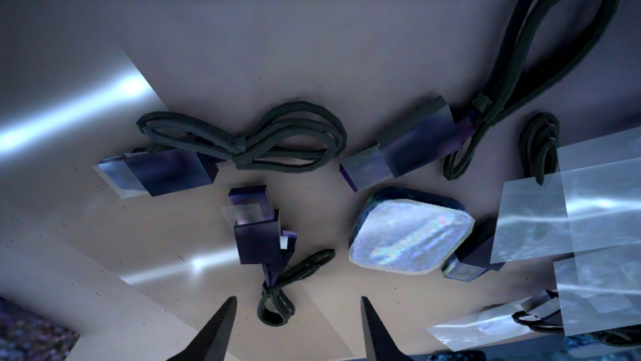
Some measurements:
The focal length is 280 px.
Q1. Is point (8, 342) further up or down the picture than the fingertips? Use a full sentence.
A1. In the picture, point (8, 342) appears further down.

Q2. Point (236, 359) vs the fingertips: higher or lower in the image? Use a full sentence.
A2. In the image, point (236, 359) appears lower than the fingertips.

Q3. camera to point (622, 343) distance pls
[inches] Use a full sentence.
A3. Seen from the camera, point (622, 343) lies at a depth of 5.9 in.

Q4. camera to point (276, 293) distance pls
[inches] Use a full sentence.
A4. Seen from the camera, point (276, 293) lies at a depth of 5.2 in.

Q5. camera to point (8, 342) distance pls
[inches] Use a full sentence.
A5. Seen from the camera, point (8, 342) lies at a depth of 5.7 in.

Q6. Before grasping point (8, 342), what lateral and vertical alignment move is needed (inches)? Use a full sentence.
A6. For a straight-on approach to point (8, 342), shift the end effector 5.9 in left and 1.6 in down.

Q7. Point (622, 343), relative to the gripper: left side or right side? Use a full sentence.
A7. Compared with the jaws, point (622, 343) is off to the right.

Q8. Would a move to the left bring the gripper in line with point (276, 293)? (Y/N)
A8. Y

